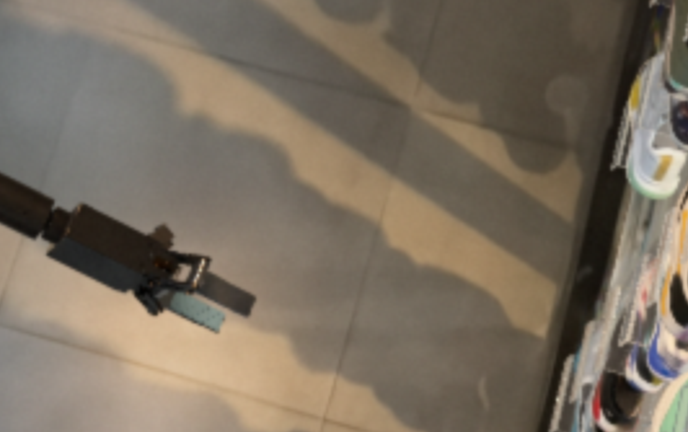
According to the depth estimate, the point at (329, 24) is 317 cm from the camera.
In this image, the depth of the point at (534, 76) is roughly 316 cm.
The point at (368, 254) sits 302 cm from the camera.
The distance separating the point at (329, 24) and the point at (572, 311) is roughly 70 cm.
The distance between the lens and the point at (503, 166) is 310 cm.
